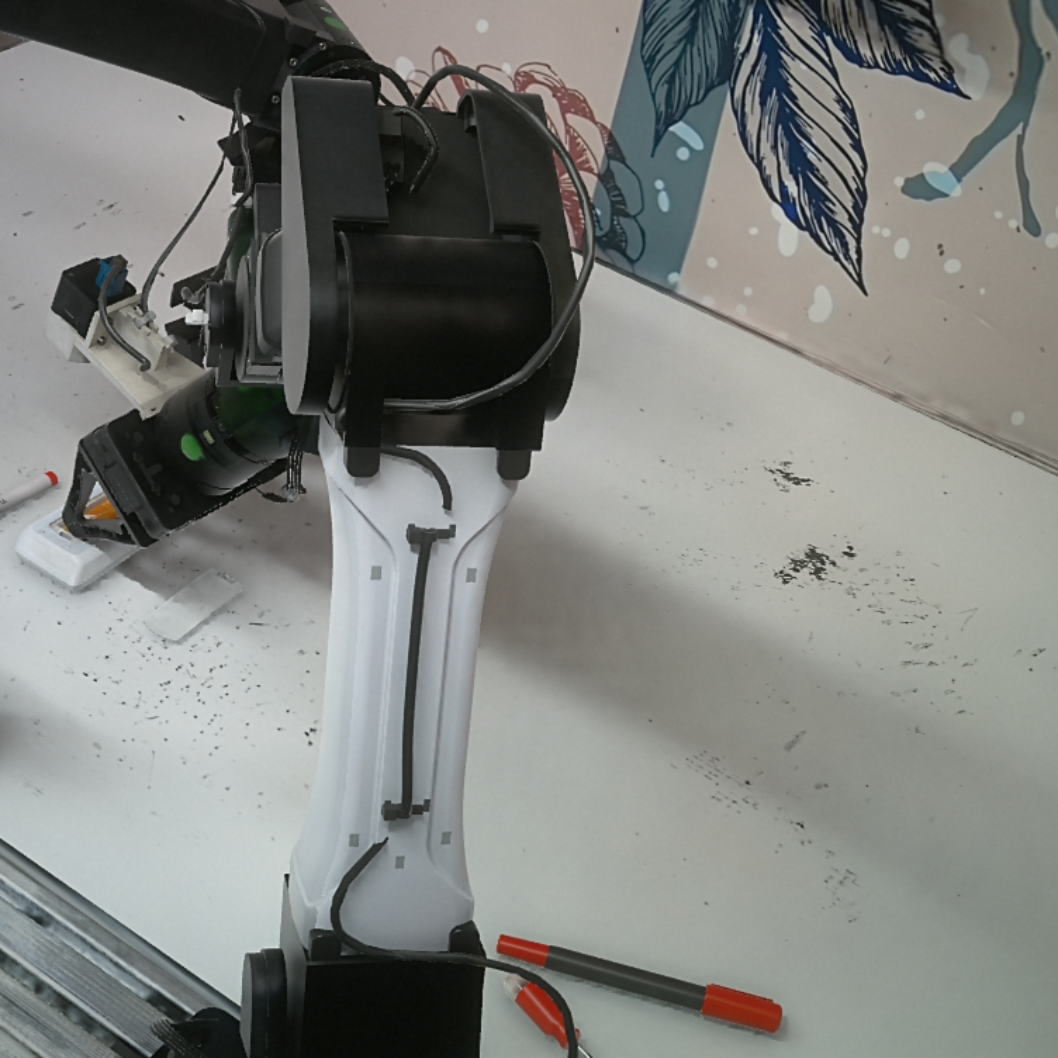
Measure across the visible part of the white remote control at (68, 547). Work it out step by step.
Physical size ~ 5.2 cm
Endpoints: (28, 525), (109, 571)
Size in the image = sqrt((109 - 28)**2 + (571 - 525)**2) = 93 px
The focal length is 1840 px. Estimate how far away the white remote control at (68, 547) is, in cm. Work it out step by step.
Distance = focal length * physical size / size in the image = 1840 * 5.2 / 93 = 102.9 cm
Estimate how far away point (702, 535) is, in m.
1.154
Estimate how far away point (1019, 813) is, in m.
1.000
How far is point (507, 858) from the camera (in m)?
0.925
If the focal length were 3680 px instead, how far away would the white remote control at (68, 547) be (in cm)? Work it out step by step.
Distance = focal length * physical size / size in the image = 3680 * 5.2 / 93 = 205.8 cm
